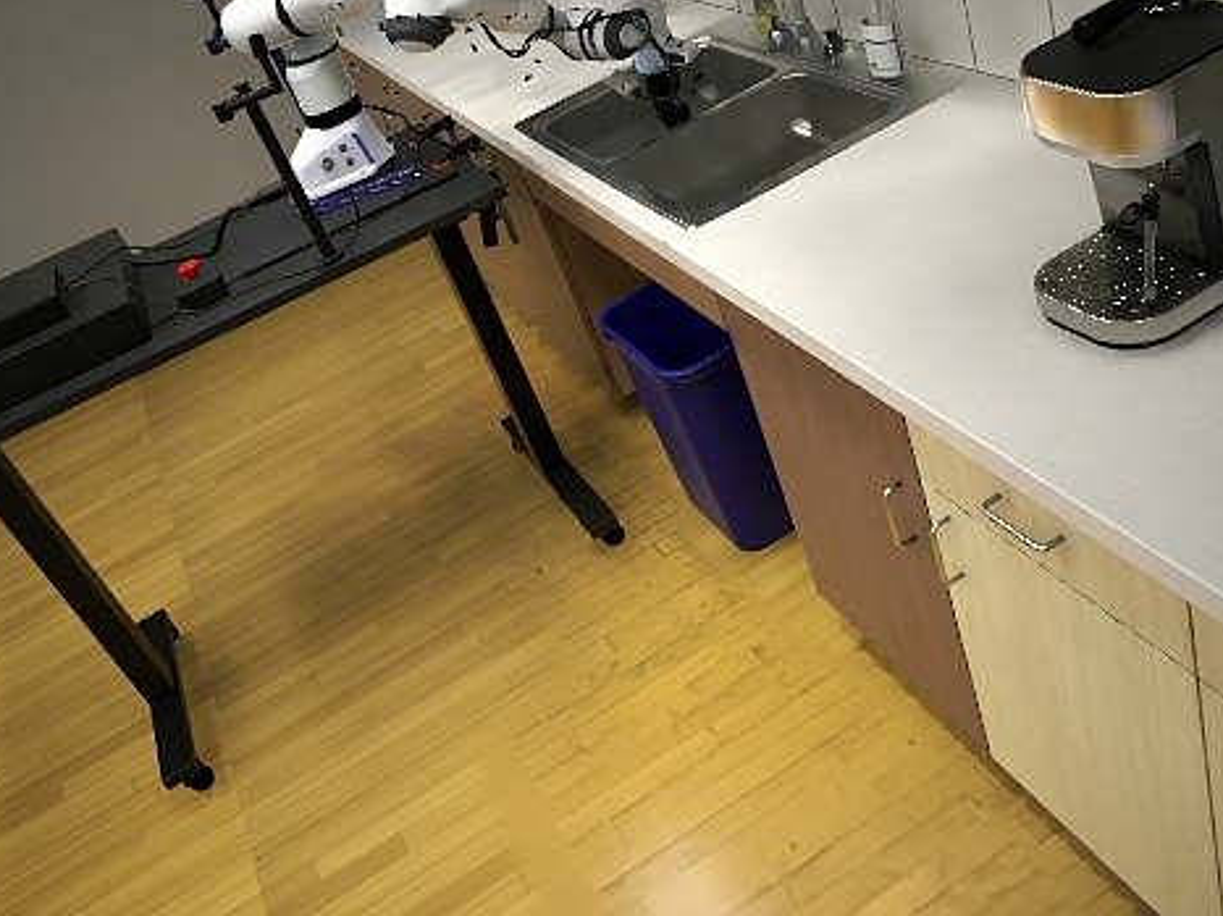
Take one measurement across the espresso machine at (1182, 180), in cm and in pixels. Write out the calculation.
Real span ≈ 33.2 cm
Edge pixels: (1170, 13), (1193, 327)
Span in pixels = sqrt((1193 - 1170)^2 + (327 - 13)^2) = 315 px
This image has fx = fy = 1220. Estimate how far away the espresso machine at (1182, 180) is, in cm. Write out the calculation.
Depth = focal length * real span / span in pixels = 1220 * 33.2 / 315 = 128.6 cm
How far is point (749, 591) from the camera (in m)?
2.49
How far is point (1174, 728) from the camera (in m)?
1.31
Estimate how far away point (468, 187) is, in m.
2.33
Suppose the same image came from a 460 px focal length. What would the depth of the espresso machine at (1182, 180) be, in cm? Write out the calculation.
Depth = focal length * real span / span in pixels = 460 * 33.2 / 315 = 48.5 cm
